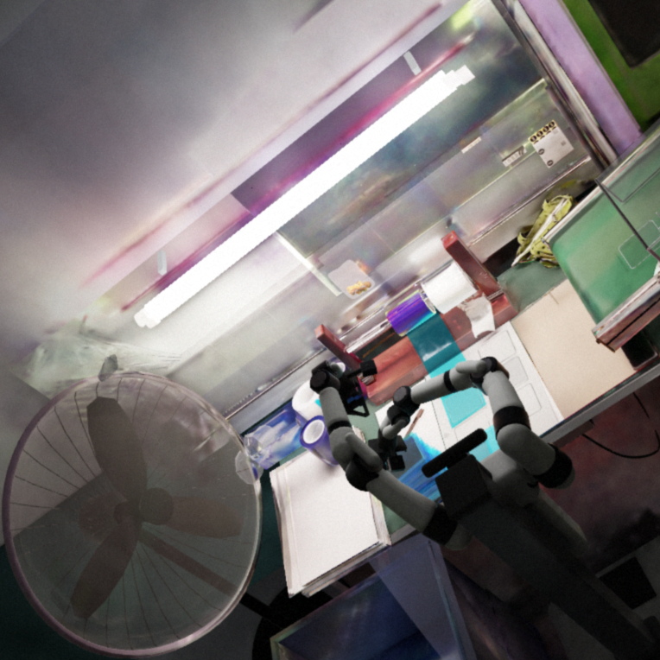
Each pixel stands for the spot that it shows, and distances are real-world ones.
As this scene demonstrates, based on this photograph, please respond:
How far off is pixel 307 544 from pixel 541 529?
0.93 m

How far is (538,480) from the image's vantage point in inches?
92.59

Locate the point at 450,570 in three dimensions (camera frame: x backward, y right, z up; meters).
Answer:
(-2.898, 0.365, -0.728)

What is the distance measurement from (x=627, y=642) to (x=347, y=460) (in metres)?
0.95

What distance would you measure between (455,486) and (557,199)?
49.46 inches

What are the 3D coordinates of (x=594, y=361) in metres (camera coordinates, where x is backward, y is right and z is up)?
(-2.787, 0.769, -0.092)

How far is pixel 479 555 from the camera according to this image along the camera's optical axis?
11.770ft

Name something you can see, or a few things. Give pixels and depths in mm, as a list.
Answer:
- reddish-brown film dispenser (453,331): 3079 mm
- large fan (146,464): 3040 mm
- green conveyor belt (599,269): 2674 mm

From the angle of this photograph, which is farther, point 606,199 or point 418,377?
point 418,377

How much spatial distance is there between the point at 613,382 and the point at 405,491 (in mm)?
770

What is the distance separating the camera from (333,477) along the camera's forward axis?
314.2 cm

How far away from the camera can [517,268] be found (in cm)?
324.4

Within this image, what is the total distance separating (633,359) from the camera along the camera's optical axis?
2690mm

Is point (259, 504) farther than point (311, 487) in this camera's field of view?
Yes

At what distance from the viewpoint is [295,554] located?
3.06m

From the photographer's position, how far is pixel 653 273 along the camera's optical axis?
2487 mm

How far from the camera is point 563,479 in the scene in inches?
91.85
